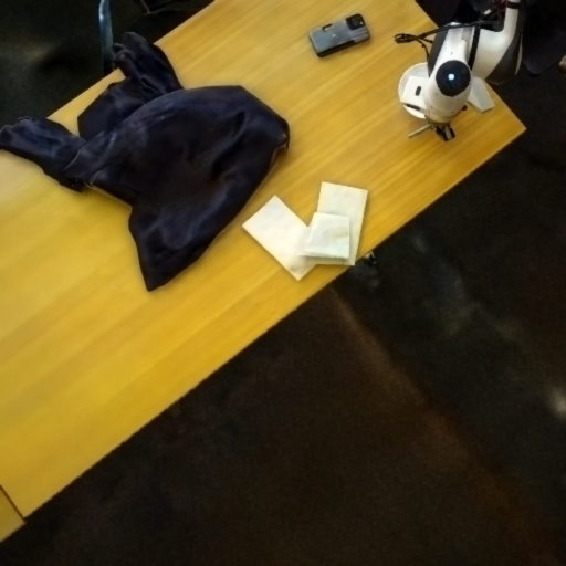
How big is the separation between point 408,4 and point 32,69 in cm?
138.8

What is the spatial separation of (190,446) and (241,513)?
0.866 ft

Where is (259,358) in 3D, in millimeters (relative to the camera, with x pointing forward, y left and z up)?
(2746, 77, -246)

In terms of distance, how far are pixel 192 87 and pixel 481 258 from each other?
3.944 feet

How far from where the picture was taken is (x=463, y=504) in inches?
105.36

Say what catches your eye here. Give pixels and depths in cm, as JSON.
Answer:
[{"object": "paper towel", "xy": [332, 201], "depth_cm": 208.1}, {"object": "phone", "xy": [350, 33], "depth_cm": 216.2}, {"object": "white paper", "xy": [275, 228], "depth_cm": 206.6}, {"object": "navy jacket", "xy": [173, 180], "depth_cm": 204.0}]

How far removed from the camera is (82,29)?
2948 millimetres

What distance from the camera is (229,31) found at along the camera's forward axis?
7.113 ft

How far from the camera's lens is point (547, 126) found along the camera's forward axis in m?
2.93

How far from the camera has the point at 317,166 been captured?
210.6cm

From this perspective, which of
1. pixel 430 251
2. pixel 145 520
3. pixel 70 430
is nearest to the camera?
pixel 70 430

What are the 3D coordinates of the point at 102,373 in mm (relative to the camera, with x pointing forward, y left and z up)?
(1994, 426, -212)

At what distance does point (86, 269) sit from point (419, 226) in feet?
4.08

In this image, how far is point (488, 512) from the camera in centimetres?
267.4

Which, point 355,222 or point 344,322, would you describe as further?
point 344,322

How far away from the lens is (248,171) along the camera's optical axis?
205.0 cm

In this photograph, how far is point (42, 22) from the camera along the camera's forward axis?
2.95 metres

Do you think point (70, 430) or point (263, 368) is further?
point (263, 368)
